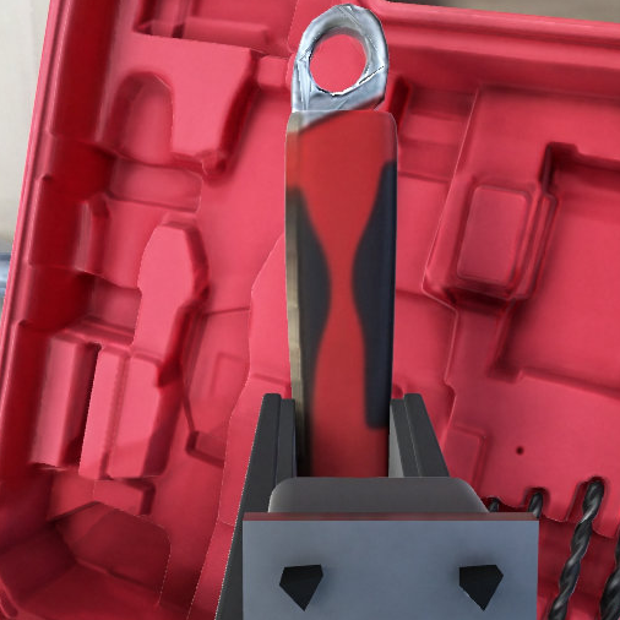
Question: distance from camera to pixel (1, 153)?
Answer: about 0.30 m

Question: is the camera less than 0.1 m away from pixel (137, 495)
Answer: no

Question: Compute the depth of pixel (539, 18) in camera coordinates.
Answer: about 0.19 m

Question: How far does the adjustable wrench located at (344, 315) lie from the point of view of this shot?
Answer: about 0.15 m

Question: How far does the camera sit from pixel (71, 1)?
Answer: about 0.24 m

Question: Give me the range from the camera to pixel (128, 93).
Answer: about 0.26 m

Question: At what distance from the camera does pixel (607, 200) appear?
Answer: about 0.21 m

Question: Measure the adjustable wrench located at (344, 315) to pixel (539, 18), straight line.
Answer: about 0.10 m

